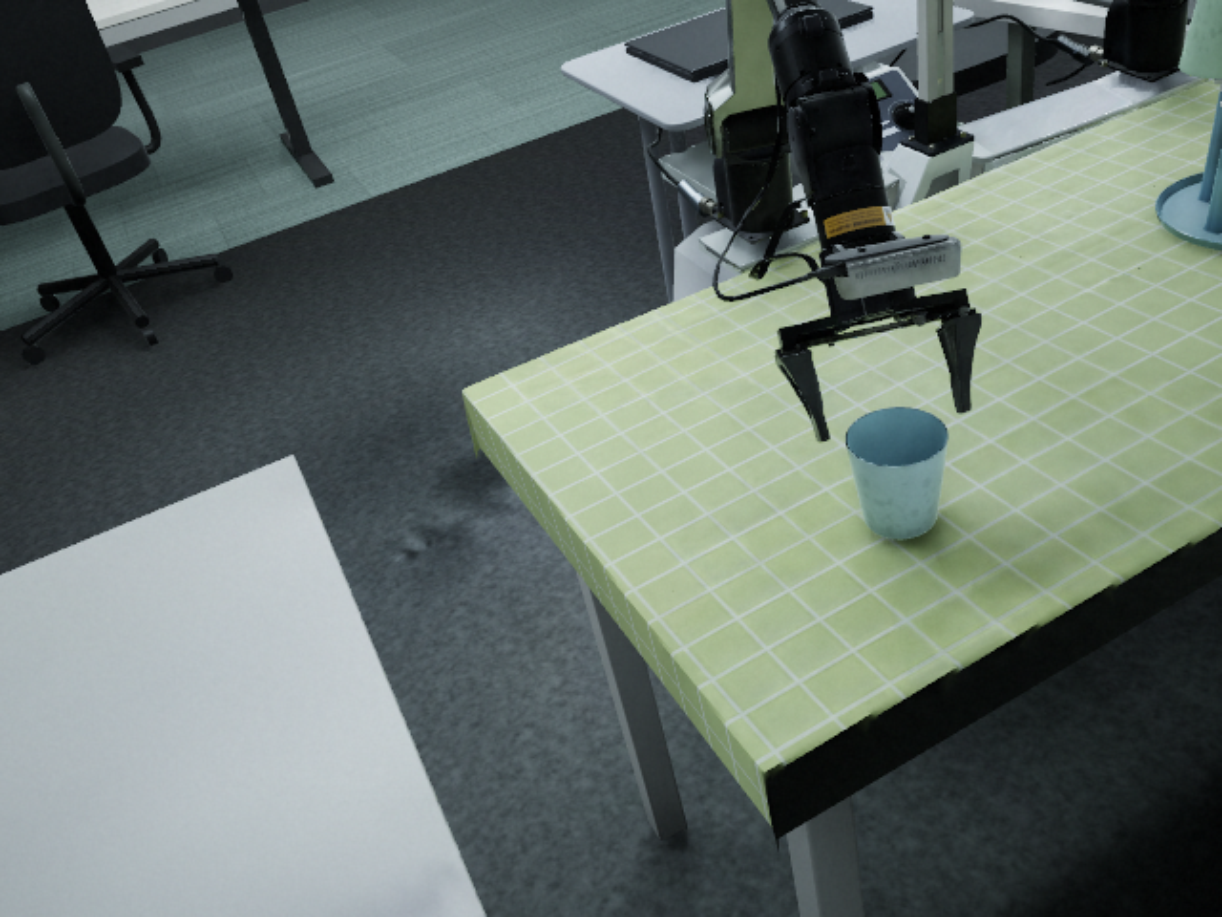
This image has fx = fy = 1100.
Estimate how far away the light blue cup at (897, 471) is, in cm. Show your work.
Actual span: about 10.2 cm
Edge pixels: (897, 407), (897, 538)
Apparent span = 538 - 407 = 131 px
Depth = focal length * actual span / apparent span = 1100 * 10.2 / 131 = 85.6 cm
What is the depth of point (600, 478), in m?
1.00
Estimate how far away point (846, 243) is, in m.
0.82
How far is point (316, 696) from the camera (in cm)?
85.1
